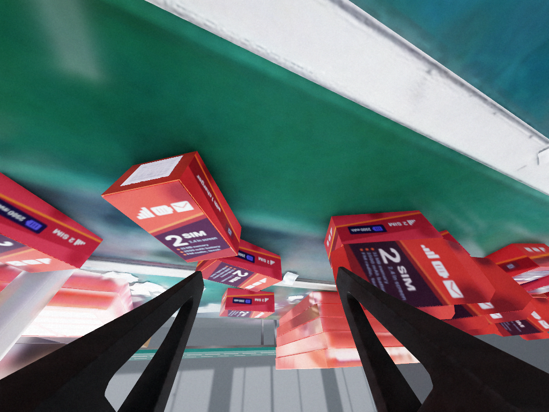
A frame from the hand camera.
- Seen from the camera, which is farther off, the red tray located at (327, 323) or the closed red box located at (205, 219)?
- I think the red tray.
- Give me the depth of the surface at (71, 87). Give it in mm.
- About 136 mm.
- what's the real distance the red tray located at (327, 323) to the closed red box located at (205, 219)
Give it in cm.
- Approximately 46.9 cm.
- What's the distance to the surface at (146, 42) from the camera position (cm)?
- Depth: 11.9 cm.
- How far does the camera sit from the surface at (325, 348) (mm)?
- 406 mm or so.
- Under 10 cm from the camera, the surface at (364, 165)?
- no
